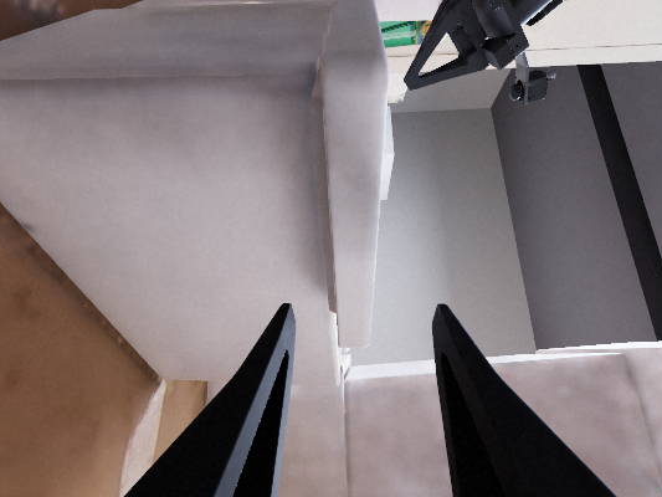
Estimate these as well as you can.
The estimated depth of the white foam lid @ (339, 153) from the camera is 10 centimetres.
A string stretched from point (586, 360) to the white foam lid @ (339, 153) would measure 40 centimetres.
Going straight from point (463, 434) to point (75, 66) covers 18 centimetres.
Straight-line distance, point (304, 162) to point (301, 355): 16 centimetres.
Point (496, 465) lies at roughly 7 centimetres from the camera.
Point (586, 360) appears at a camera distance of 34 centimetres.
The straight-line distance between point (496, 465) and point (224, 450) is 6 centimetres.
